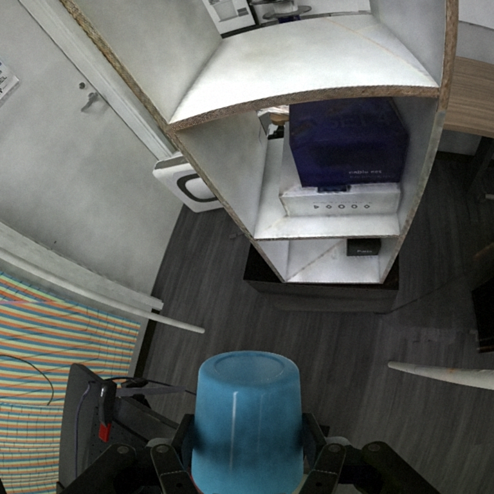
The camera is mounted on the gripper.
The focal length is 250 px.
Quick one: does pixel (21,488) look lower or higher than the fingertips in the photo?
lower
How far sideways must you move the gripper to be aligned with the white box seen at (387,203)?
right 253 millimeters
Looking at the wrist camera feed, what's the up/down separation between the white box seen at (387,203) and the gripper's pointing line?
up 219 millimeters
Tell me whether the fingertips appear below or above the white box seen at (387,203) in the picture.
below
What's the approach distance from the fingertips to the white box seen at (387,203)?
240 millimeters
